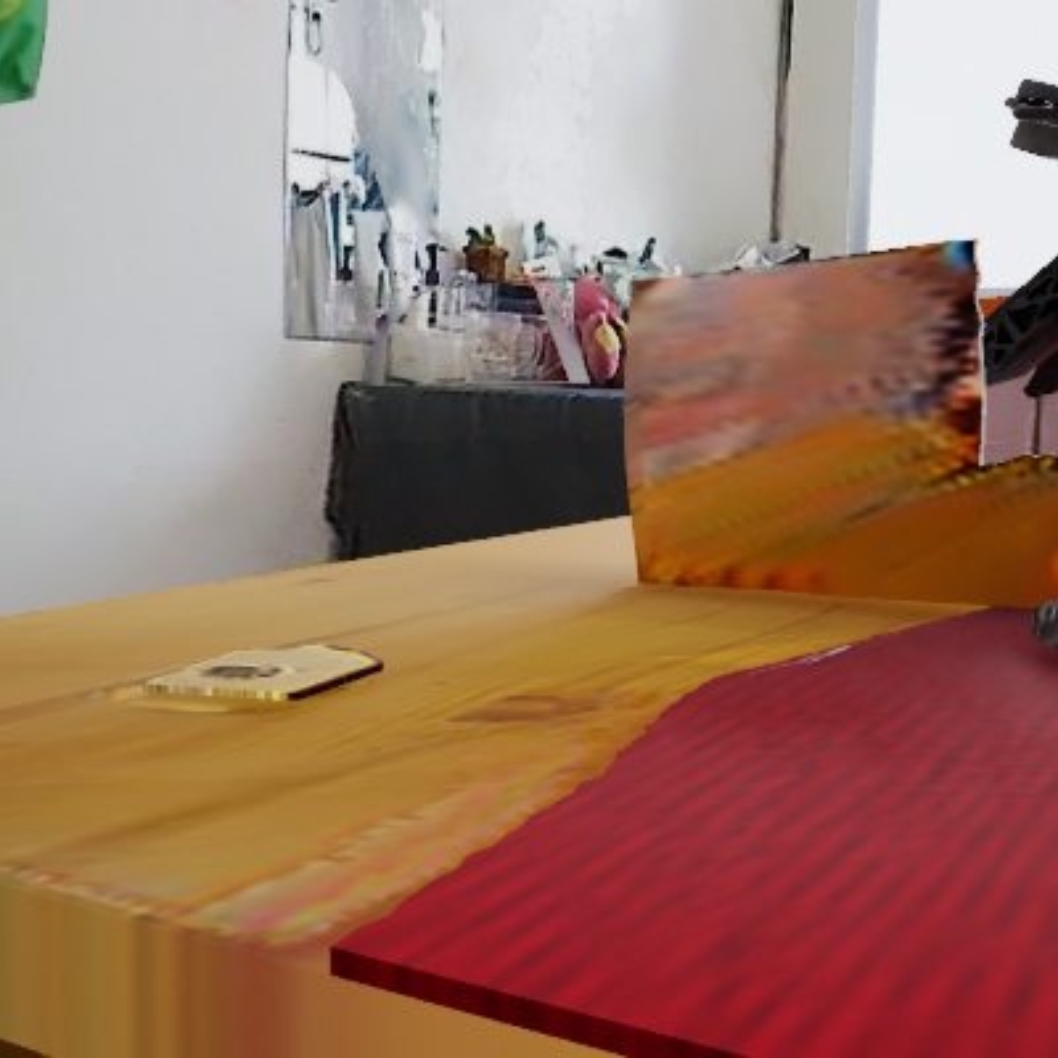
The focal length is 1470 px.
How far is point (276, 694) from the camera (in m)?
0.346
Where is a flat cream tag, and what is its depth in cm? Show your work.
Pixel: (289, 670)
Endpoints: (172, 673), (374, 673)
Size in pixels = 374 − 172 = 202 px
Real size ≈ 5.0 cm
Depth = focal length × real size / size in pixels = 1470 × 5.0 / 202 = 36.4 cm
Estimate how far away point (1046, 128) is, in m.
0.615
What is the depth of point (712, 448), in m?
0.545
